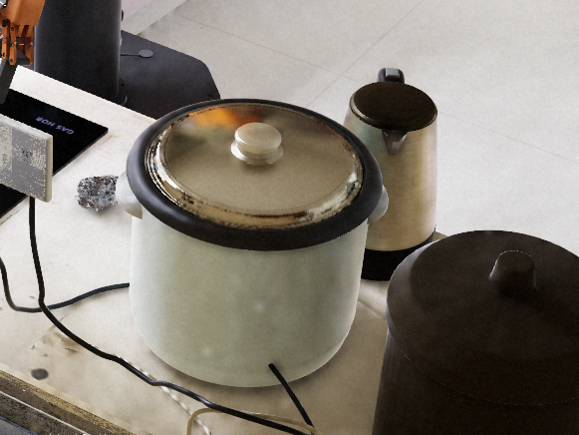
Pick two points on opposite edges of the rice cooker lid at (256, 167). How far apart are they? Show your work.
Real size ~ 25.3 cm
Endpoints: (147, 167), (361, 167)
Size in the image = 361 - 147 = 214 px
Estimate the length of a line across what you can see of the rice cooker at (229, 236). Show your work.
Real size ~ 30.2 cm
Endpoints: (117, 202), (360, 276)
Size in the image = sqrt((360 - 117)**2 + (276 - 202)**2) = 254 px
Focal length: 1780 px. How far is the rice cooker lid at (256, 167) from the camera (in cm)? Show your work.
Depth = focal length * real size / size in the image = 1780 * 25.3 / 214 = 210.4 cm
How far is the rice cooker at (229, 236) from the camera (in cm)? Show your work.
Depth = focal length * real size / size in the image = 1780 * 30.2 / 254 = 211.6 cm
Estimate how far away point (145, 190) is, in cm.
204.7
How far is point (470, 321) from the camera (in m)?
1.87
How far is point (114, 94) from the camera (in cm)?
330.2
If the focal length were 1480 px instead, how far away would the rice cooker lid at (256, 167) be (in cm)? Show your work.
Depth = focal length * real size / size in the image = 1480 * 25.3 / 214 = 175.0 cm
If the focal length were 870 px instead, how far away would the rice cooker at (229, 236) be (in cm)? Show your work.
Depth = focal length * real size / size in the image = 870 * 30.2 / 254 = 103.4 cm
